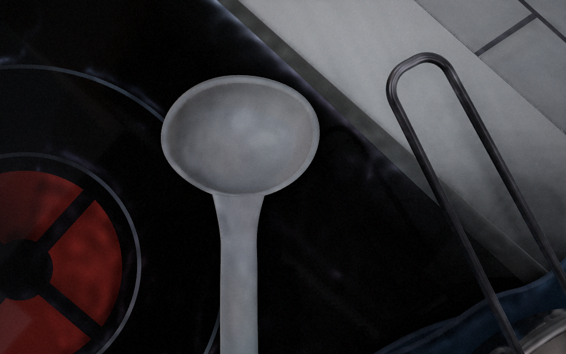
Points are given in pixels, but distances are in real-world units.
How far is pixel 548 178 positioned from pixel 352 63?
67 millimetres

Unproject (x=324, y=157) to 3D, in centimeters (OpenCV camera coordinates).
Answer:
(1.1, -0.5, 18.1)

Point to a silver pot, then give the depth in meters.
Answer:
(544,326), 0.146 meters

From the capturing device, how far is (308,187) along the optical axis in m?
0.18

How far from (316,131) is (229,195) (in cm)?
2.8

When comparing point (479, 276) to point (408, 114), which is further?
point (408, 114)

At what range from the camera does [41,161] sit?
0.562 feet

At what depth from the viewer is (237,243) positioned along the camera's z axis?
0.556 feet

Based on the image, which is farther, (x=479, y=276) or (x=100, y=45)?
(x=100, y=45)

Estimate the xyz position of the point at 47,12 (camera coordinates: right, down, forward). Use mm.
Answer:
(-63, -44, 175)

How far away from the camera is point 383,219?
0.594 ft

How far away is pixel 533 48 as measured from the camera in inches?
6.72

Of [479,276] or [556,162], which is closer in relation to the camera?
[479,276]

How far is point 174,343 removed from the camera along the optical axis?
0.562 ft

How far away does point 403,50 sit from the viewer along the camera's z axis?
0.625ft

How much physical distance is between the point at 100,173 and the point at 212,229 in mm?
33

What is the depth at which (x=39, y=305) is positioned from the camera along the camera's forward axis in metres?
0.17

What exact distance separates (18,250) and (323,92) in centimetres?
9.1
